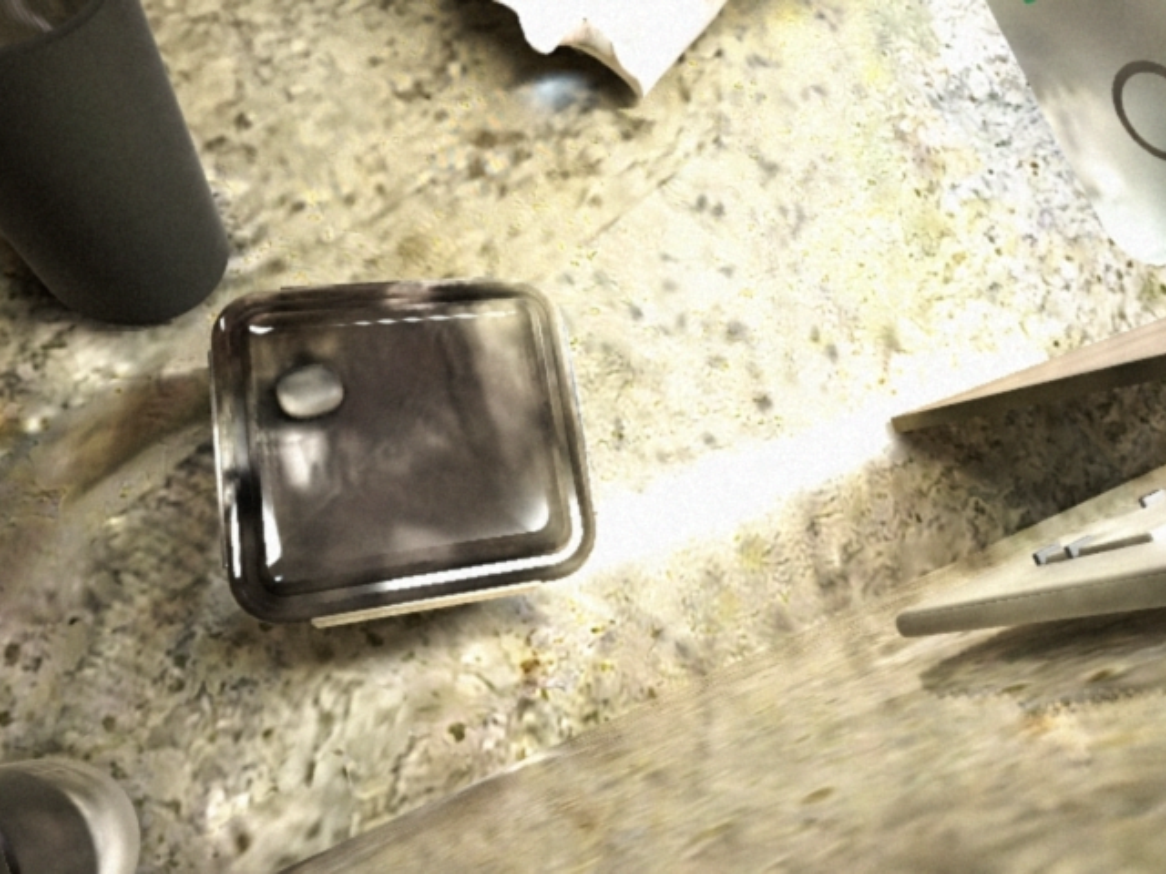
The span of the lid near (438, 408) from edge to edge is 12 centimeters.
